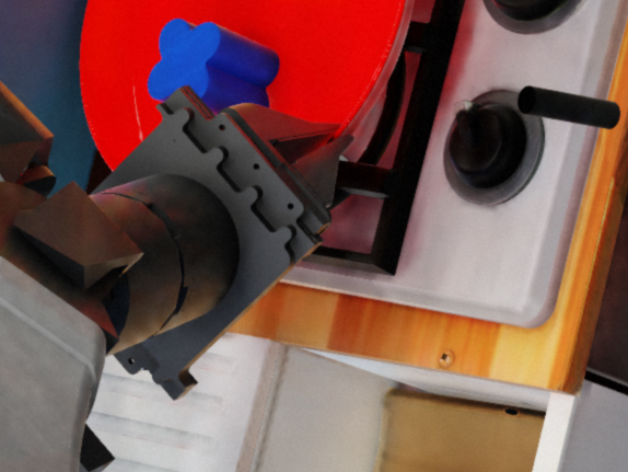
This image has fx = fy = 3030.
Can you tell if point (x=254, y=360) is closer to the camera than point (x=239, y=148)?
A. Yes
B. No
B

Can you tell if point (x=573, y=59) is closer to the camera than point (x=8, y=469)?
A. No
B. Yes
A

How far does point (x=254, y=360) sit from point (x=339, y=148)?
A. 0.34 meters
B. 0.16 meters
B

Work out how far point (x=244, y=159) is from the camera's viewpoint.
A. 1.15 meters
B. 0.11 meters
C. 0.52 meters
D. 0.24 meters
A

camera to point (x=428, y=198) distance pls
A. 2.35 meters
B. 1.28 meters
C. 4.29 meters
D. 0.70 meters
B

depth from camera for point (x=339, y=148)
A. 2.01 meters
B. 3.34 meters
C. 0.73 meters
D. 1.21 meters
D

